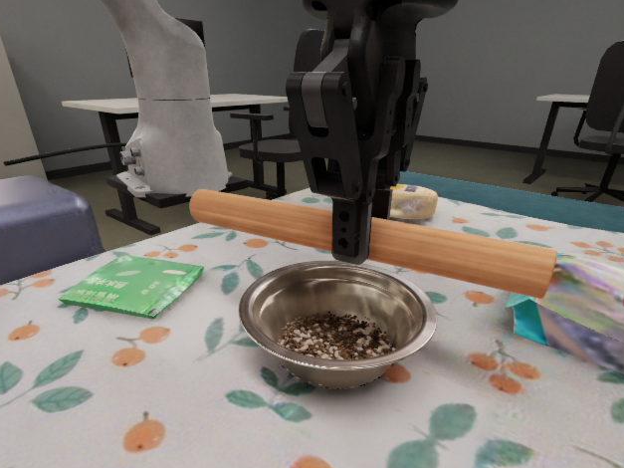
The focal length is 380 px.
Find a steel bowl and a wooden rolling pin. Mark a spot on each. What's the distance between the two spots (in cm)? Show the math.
Steel bowl: pixel (256, 314), depth ≈ 26.3 cm
Wooden rolling pin: pixel (487, 269), depth ≈ 19.8 cm
Gap in the image plane ≈ 13.2 cm
Depth gap = 26.3 - 19.8 = 6.5 cm
Total distance = √(gap in the image plane² + depth gap²) = √(13.2² + 6.5²) = 14.7 cm
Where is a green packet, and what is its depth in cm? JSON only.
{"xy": [158, 286], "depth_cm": 35.0}
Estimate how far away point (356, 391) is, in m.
0.25
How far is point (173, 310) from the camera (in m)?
0.33
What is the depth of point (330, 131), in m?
0.16
